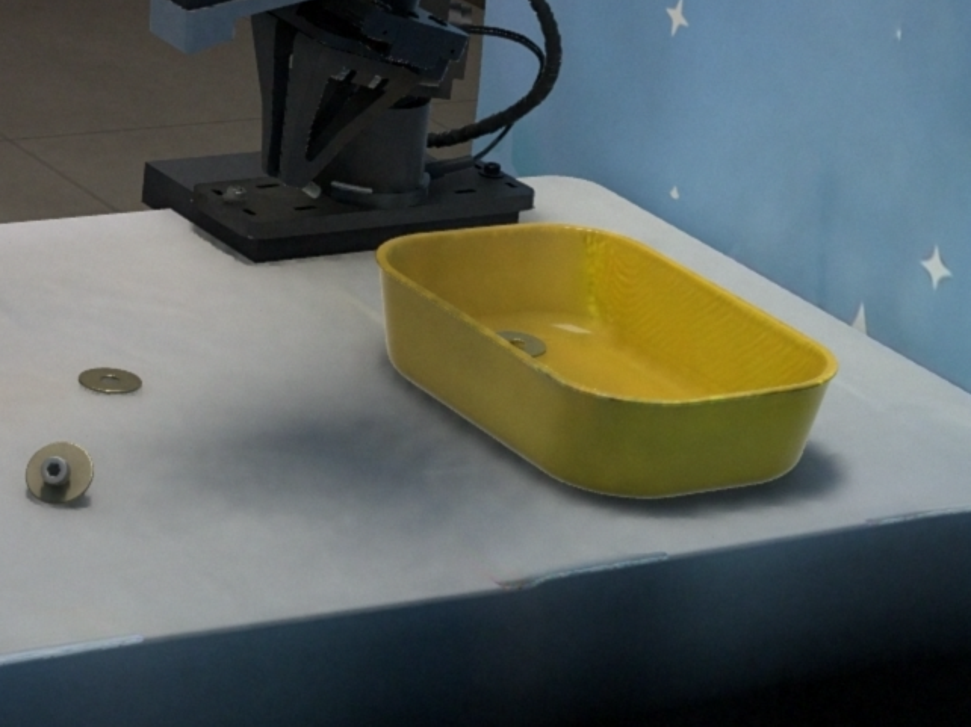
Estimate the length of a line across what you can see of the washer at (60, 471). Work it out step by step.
True size ≈ 3.2 cm
Edge pixels: (35, 497), (83, 449)
Apparent size = √((83 - 35)² + (497 - 449)²) = 68 px
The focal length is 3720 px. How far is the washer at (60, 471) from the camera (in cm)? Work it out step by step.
Depth = focal length · true size / apparent size = 3720 · 3.2 / 68 = 175.1 cm
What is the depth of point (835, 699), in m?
1.86
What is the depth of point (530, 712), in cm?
174.5
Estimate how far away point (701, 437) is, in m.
1.80
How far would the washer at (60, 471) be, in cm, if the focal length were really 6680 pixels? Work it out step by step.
Depth = focal length · true size / apparent size = 6680 · 3.2 / 68 = 314.4 cm
